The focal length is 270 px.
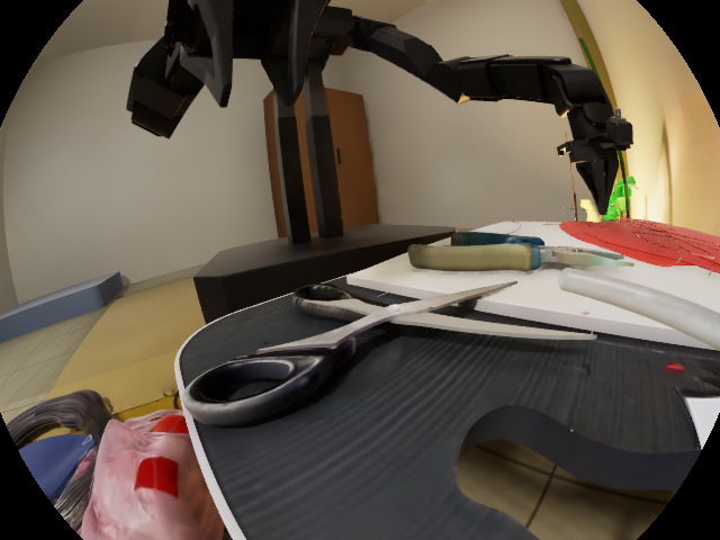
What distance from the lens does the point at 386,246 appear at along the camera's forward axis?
499 millimetres

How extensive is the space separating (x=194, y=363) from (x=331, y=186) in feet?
2.164

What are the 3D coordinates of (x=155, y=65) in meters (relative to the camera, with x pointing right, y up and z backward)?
(-0.260, 0.260, -0.195)

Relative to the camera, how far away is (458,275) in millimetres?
162

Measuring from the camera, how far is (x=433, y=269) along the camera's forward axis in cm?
17.7

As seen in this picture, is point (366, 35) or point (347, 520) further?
point (366, 35)

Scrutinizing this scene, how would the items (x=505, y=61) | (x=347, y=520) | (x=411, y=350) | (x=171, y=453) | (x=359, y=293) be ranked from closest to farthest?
1. (x=347, y=520)
2. (x=411, y=350)
3. (x=359, y=293)
4. (x=171, y=453)
5. (x=505, y=61)

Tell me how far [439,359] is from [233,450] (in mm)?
72

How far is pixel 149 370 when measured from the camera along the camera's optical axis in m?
0.511

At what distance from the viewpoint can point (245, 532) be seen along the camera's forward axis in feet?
0.100

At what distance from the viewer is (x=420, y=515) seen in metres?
0.034

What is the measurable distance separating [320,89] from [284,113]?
0.132m

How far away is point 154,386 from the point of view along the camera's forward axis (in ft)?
1.468

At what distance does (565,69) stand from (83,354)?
1.455 meters

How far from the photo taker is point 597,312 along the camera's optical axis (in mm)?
80

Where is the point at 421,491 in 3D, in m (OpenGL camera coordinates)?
(0.013, -0.045, -0.040)

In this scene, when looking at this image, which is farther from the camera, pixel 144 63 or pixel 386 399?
pixel 144 63
